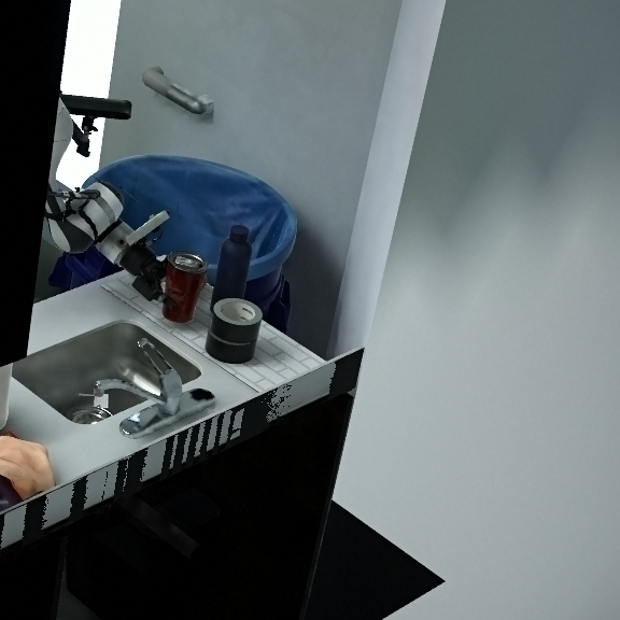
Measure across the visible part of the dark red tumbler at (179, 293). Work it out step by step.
Real size ≈ 7.8 cm
Edge pixels: (164, 290), (198, 297)
Size in the image = √((198 - 164)² + (297 - 290)²) = 35 px
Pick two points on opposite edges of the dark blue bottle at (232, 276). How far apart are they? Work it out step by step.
Real size ≈ 7.1 cm
Edge pixels: (216, 274), (247, 279)
Size in the image = √((247 - 216)² + (279 - 274)²) = 31 px
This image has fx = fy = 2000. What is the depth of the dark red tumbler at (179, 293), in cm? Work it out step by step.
Depth = focal length · real size / size in the image = 2000 · 7.8 / 35 = 445.7 cm
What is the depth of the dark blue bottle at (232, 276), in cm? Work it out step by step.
Depth = focal length · real size / size in the image = 2000 · 7.1 / 31 = 458.1 cm
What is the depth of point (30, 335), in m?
4.421
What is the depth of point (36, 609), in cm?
399.0
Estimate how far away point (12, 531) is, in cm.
379.6
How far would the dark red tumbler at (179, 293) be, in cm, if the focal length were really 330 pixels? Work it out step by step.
Depth = focal length · real size / size in the image = 330 · 7.8 / 35 = 73.5 cm
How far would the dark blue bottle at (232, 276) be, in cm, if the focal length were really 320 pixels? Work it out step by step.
Depth = focal length · real size / size in the image = 320 · 7.1 / 31 = 73.3 cm
